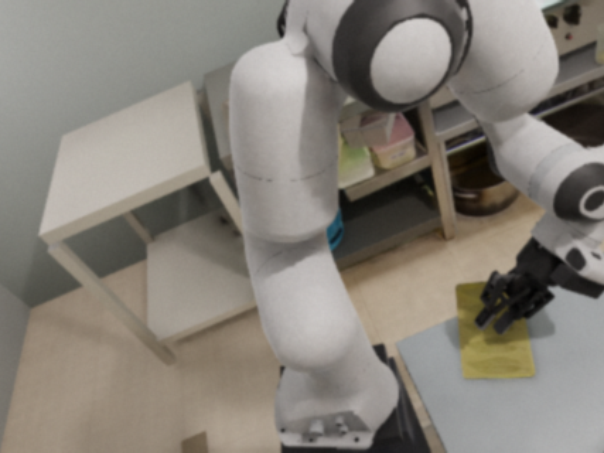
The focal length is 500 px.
- How distant is point (558, 452) from the plastic container located at (388, 155)? Use mm.
= 1187
- For this photo, is point (590, 387) or the plastic container located at (388, 155) closer to the camera?
= point (590, 387)
- With point (582, 252) as zero, what's the depth of point (507, 184)? Use mm.
= 1310
- Give an estimate of the distance between point (266, 208) and point (590, 387). Use mm.
= 617
